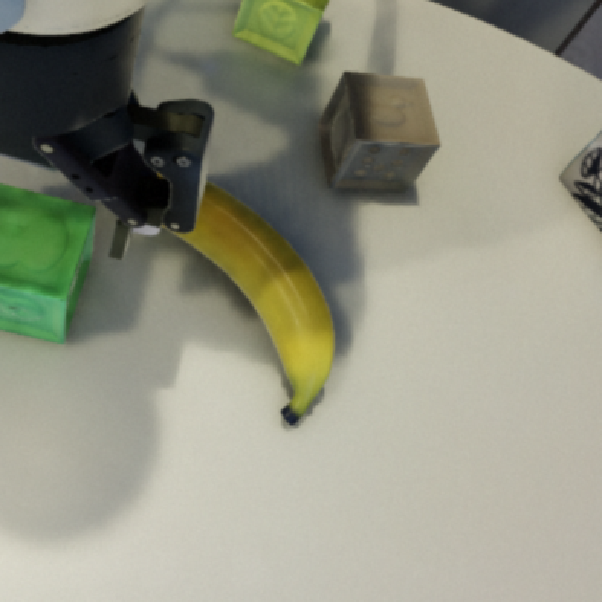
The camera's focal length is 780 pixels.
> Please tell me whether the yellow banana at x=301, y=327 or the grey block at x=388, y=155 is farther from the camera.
grey block
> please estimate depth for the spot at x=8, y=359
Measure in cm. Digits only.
39.1
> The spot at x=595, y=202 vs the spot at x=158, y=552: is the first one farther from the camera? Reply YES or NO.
YES
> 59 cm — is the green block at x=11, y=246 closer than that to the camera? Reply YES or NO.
YES
